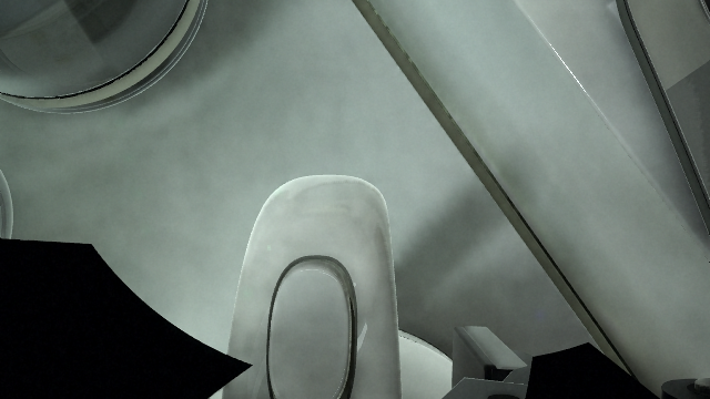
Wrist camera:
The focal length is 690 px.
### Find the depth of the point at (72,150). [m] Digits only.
0.373

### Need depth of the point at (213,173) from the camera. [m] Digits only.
0.369

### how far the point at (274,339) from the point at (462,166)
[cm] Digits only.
25.1

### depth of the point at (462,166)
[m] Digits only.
0.366

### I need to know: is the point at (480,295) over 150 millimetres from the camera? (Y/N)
Y

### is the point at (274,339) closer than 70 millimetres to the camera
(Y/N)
N

